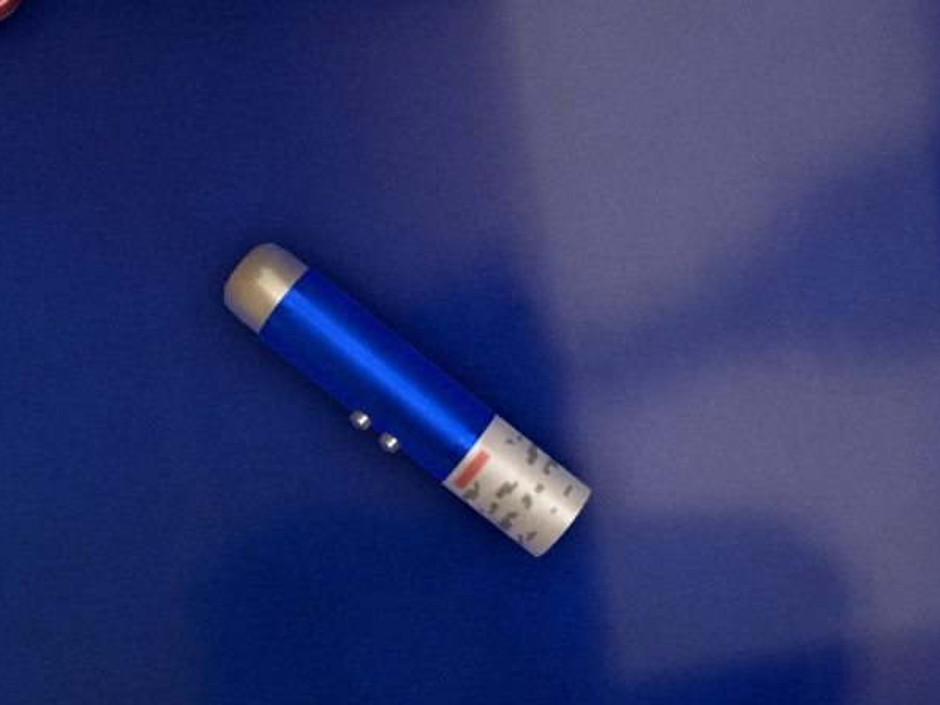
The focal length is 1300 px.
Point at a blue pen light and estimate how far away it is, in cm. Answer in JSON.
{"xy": [495, 476], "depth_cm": 19.2}
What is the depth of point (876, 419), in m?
0.20
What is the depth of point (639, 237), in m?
0.20
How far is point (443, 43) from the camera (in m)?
0.19
